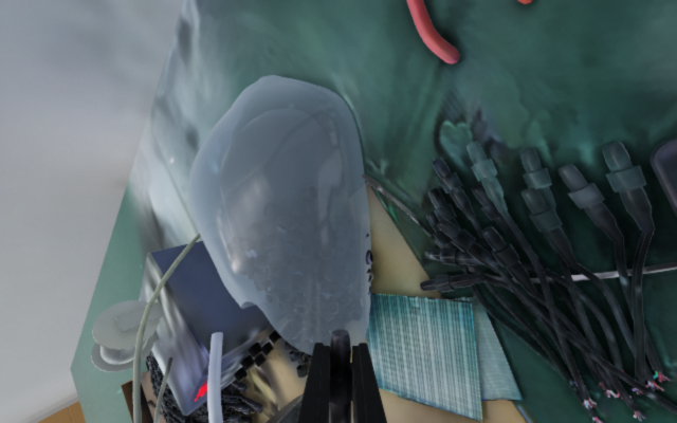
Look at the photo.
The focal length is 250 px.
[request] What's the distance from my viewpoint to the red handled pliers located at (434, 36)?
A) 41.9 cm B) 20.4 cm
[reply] B
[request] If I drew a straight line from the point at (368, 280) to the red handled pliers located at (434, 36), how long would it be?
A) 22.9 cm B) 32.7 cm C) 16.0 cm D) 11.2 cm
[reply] A
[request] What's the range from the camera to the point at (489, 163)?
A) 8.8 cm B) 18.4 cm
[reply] B
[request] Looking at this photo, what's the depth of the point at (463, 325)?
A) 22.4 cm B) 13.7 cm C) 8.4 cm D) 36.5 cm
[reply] A
